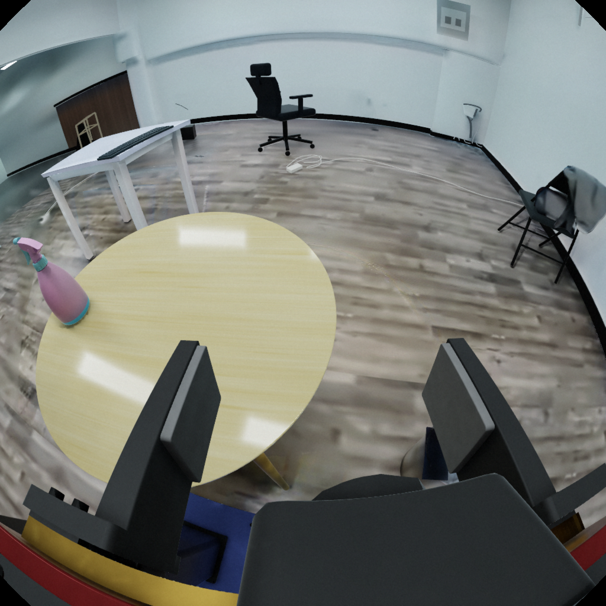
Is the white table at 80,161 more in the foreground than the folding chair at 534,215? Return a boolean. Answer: True
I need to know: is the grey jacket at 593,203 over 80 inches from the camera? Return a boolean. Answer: False
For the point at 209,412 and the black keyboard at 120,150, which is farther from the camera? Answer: The black keyboard at 120,150.
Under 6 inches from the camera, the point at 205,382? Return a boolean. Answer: True
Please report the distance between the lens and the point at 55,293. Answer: About 14.2 inches.
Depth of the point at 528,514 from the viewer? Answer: About 0.5 inches.
